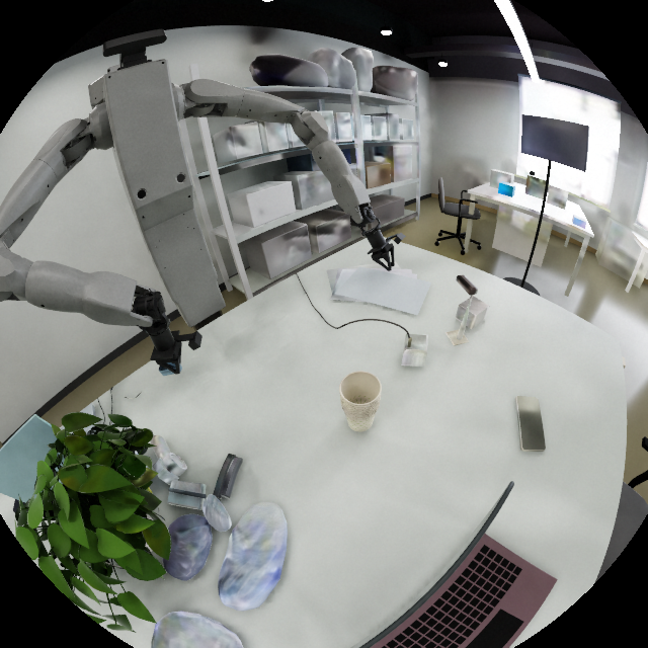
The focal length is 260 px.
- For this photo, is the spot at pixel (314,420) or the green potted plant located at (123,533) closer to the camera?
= green potted plant located at (123,533)
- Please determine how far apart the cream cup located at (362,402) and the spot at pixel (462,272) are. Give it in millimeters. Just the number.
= 747
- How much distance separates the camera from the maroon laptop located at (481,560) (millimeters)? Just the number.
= 250
